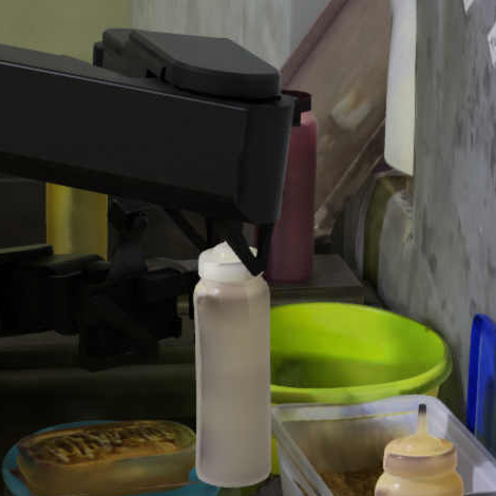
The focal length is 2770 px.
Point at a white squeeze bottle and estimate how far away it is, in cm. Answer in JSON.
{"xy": [236, 445], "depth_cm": 235.8}
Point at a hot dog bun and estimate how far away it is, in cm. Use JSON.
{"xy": [125, 449], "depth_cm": 259.3}
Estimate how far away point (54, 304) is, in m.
2.48
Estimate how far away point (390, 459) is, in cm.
211.7
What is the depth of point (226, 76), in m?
1.92
